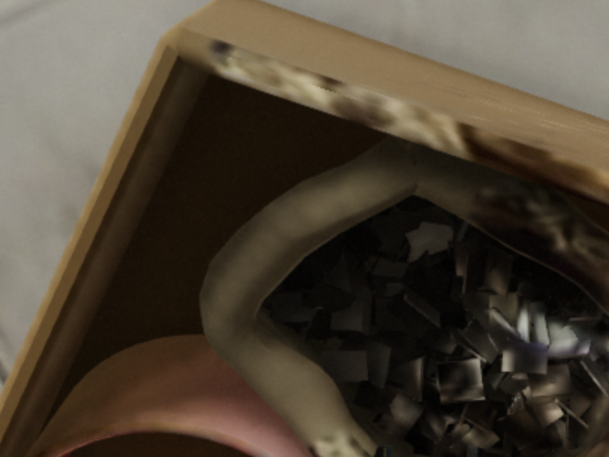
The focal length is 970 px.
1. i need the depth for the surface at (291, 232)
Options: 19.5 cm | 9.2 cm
19.5 cm
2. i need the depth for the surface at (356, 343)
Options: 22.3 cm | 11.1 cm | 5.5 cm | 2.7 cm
22.3 cm
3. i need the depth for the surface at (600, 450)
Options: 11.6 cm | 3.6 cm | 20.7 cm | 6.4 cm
20.7 cm
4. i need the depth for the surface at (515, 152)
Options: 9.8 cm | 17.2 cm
17.2 cm
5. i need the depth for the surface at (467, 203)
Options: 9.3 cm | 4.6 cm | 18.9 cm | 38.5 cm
18.9 cm
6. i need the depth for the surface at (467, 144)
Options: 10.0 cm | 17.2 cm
17.2 cm
